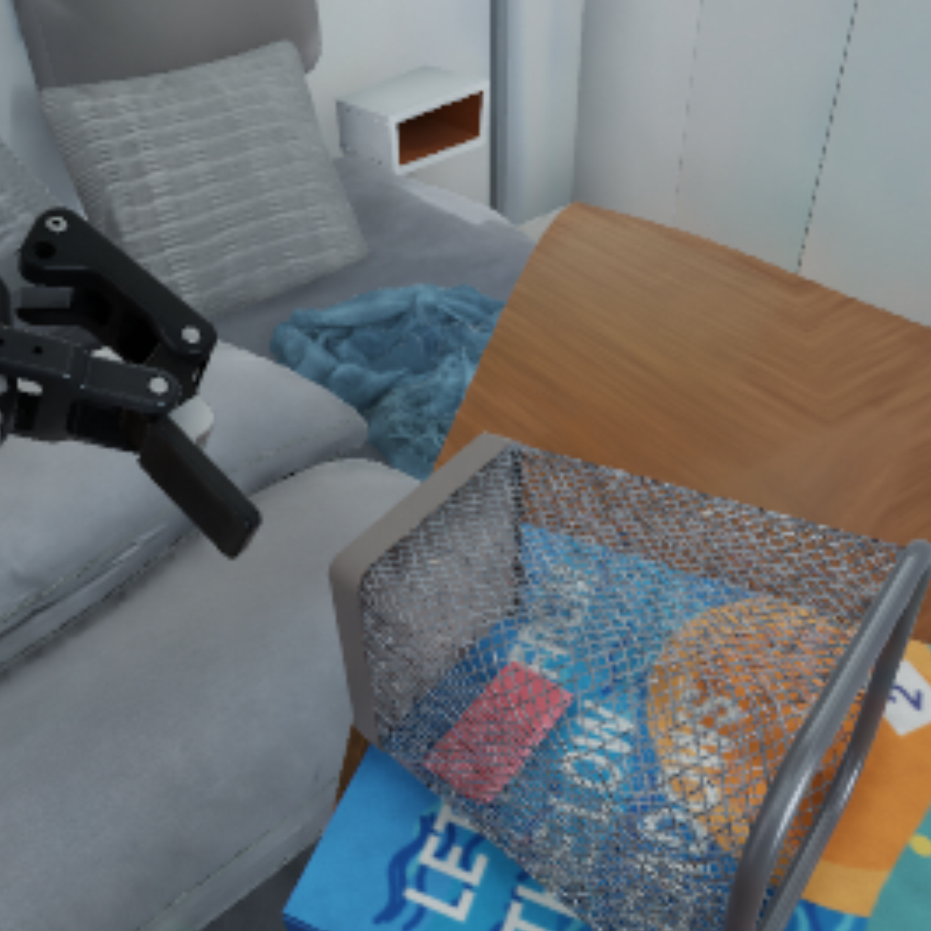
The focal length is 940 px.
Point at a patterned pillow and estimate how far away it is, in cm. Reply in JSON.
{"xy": [211, 138], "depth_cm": 155.9}
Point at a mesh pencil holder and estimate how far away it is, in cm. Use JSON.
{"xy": [390, 544], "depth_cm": 24.6}
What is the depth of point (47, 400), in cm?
23.7
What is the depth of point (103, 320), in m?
0.269
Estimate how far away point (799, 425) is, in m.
0.477
